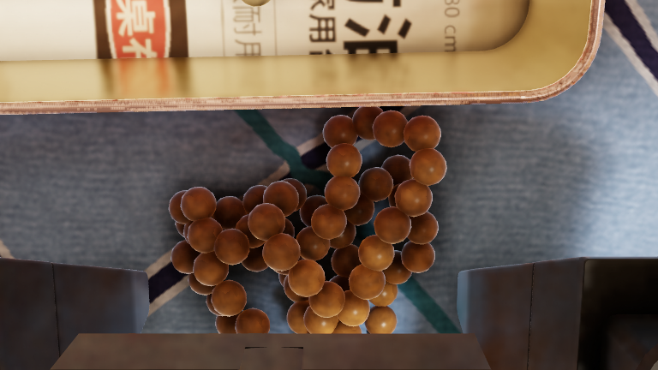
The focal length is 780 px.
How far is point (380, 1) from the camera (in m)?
0.175
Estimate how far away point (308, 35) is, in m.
0.177
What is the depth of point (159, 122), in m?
0.188
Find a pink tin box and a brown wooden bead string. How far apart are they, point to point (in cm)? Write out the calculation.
Pink tin box: at (533, 69), depth: about 15.1 cm
Brown wooden bead string: at (349, 294), depth: about 17.7 cm
Gap in the image plane: about 5.8 cm
Depth gap = 17.7 - 15.1 = 2.6 cm
Straight-line distance = sqrt(gap in the image plane^2 + depth gap^2) = sqrt(5.8^2 + 2.6^2) = 6.4 cm
